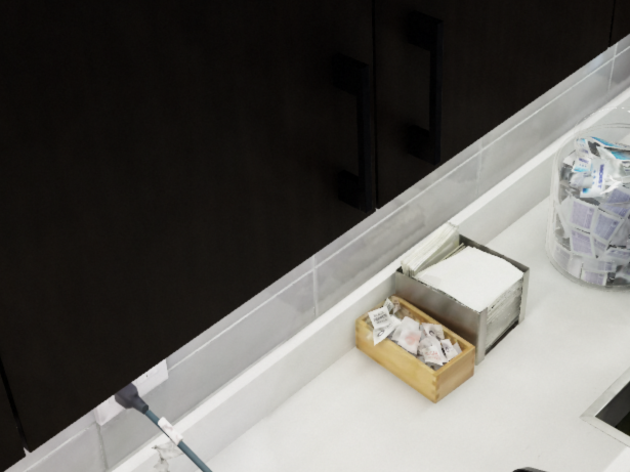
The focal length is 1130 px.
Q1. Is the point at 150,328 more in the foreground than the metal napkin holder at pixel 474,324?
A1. Yes.

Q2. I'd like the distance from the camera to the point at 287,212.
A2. 1.01 metres.

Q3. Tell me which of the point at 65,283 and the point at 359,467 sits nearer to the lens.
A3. The point at 65,283.

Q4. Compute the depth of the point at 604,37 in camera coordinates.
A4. 1.33 metres.

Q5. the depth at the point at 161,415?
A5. 1.57 metres.

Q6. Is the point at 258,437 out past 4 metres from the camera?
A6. No.

